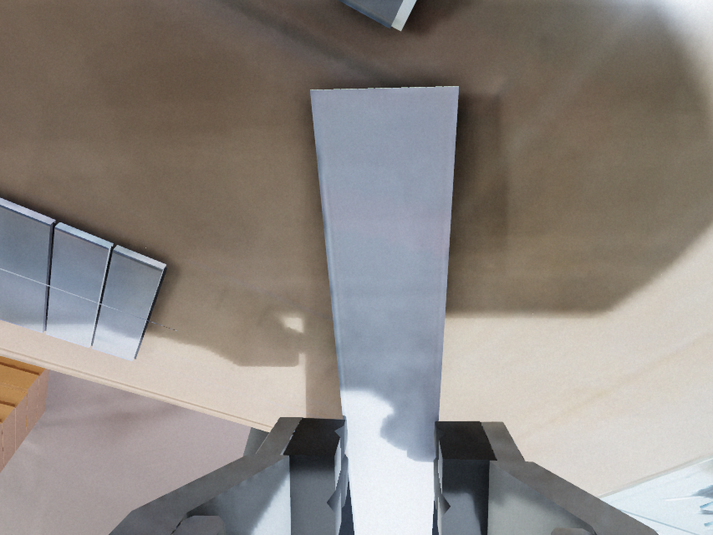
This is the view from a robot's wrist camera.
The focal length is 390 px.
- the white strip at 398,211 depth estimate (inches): 2.5
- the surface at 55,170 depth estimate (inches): 3.0
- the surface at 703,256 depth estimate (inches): 3.0
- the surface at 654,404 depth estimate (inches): 4.5
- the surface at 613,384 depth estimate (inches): 4.3
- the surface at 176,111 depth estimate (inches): 2.6
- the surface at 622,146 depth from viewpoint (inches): 2.5
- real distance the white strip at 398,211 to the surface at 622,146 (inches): 1.6
